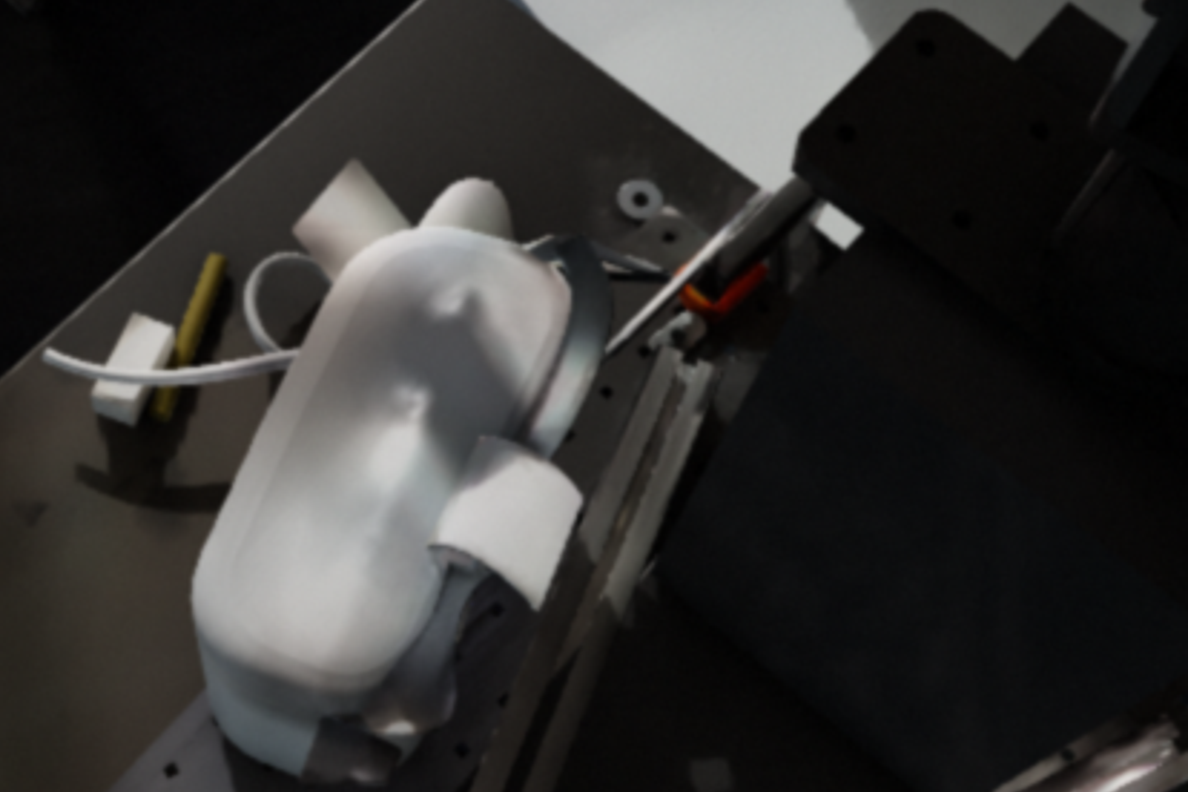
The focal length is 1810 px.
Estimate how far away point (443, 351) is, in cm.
60.9
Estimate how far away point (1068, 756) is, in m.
0.702
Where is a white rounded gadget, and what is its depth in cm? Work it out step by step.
Pixel: (403, 463)
Opposite edges: (283, 768), (525, 244)
Size in pixels = √((525 − 283)² + (768 − 244)²) = 577 px
True size ≈ 20.2 cm
Depth = focal length × true size / size in pixels = 1810 × 20.2 / 577 = 63.4 cm
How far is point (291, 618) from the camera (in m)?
0.566
